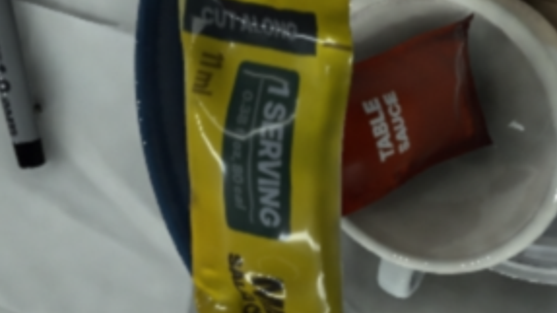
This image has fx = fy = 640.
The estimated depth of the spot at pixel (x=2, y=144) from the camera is 24.2 centimeters.
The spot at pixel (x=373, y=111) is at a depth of 14.5 centimeters.
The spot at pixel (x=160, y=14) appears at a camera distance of 14.7 centimeters.
